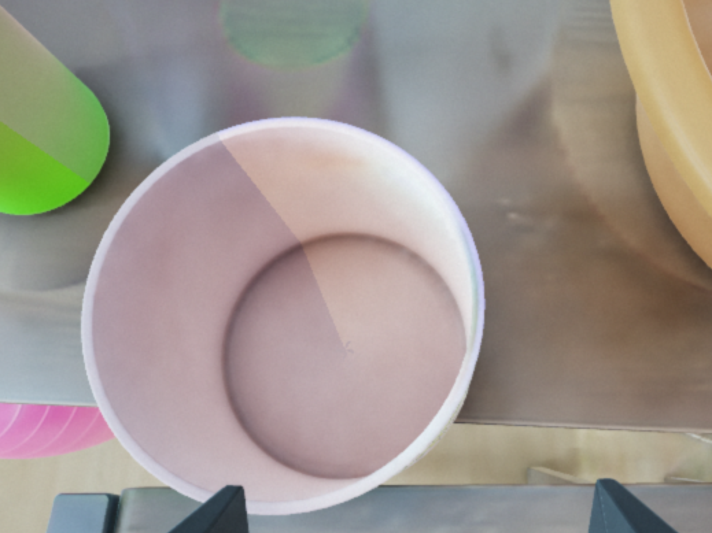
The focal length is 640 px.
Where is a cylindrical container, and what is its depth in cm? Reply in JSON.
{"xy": [328, 333], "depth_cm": 28.1}
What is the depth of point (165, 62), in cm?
32.1
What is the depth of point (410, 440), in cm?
26.9
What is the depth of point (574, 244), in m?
0.297
